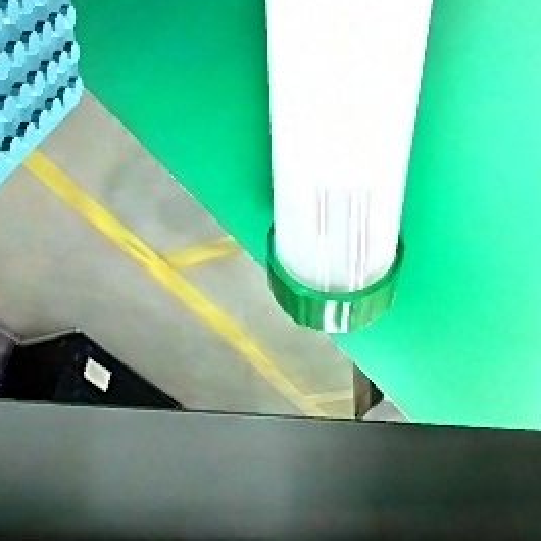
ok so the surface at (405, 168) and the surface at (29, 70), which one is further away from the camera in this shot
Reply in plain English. The surface at (405, 168) is farther.
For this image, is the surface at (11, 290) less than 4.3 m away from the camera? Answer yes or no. yes
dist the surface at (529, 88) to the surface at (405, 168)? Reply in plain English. About 0.05 m, straight-line.
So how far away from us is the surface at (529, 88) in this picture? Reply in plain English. Roughly 0.23 m from the viewpoint.
